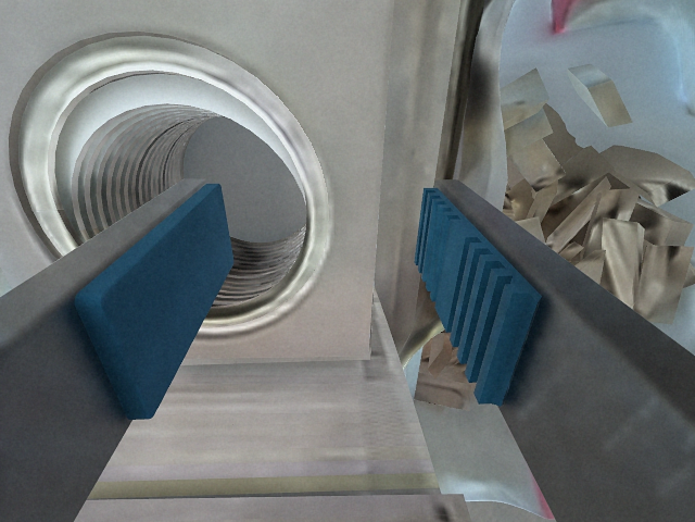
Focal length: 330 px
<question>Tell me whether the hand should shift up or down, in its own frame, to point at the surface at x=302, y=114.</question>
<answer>Up</answer>
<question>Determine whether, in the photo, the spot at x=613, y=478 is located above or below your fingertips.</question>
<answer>Below</answer>
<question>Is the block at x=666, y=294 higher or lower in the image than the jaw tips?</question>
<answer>Lower</answer>
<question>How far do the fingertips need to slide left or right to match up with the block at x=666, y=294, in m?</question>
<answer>Right 0.321 meters</answer>
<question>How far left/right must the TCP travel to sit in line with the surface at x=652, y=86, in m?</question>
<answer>Right 0.193 meters</answer>
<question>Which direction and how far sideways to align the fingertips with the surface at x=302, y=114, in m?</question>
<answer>Left 0.006 meters</answer>
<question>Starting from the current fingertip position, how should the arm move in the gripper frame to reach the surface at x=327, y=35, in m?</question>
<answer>Right 0.002 meters, up 0.042 meters, forward 0.022 meters</answer>
